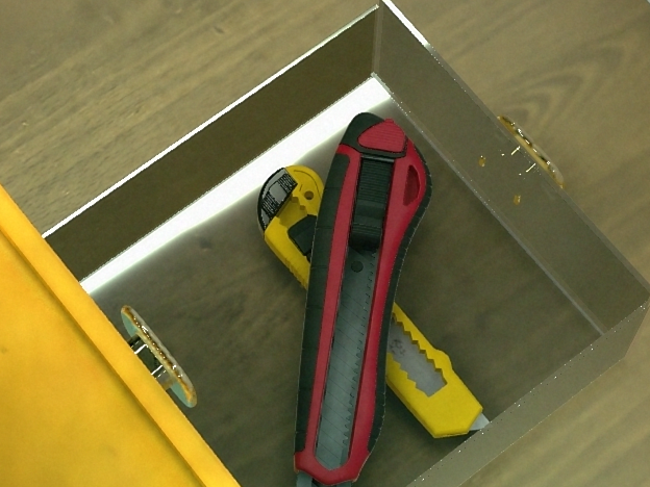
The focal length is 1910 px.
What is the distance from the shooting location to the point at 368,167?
2.438ft

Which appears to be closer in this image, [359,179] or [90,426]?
[90,426]

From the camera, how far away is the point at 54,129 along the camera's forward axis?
796mm

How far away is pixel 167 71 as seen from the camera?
31.77 inches

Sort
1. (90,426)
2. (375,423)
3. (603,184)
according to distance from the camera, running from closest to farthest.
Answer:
(90,426) < (375,423) < (603,184)

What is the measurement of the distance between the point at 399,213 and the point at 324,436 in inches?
3.58

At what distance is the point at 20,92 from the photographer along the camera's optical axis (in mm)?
802

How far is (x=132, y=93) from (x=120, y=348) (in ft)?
0.74

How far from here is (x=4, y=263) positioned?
615mm

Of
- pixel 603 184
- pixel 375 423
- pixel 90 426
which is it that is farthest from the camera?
pixel 603 184

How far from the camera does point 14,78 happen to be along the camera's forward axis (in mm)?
805

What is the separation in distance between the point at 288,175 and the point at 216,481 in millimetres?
207

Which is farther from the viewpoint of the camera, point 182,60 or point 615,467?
point 182,60

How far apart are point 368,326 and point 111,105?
15.6cm

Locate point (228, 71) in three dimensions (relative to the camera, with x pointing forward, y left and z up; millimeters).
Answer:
(807, 41, 73)

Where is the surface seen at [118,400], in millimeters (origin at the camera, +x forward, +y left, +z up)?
(598, 65, -49)

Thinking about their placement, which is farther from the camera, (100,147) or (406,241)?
(100,147)

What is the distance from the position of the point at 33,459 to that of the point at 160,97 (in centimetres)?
24.9

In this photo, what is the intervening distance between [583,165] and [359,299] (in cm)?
12.3

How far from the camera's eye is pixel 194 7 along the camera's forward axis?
2.687 ft

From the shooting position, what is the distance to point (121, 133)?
0.80 meters

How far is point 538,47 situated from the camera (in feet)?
2.67

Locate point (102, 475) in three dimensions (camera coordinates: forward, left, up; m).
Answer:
(0.589, 0.068, -0.071)
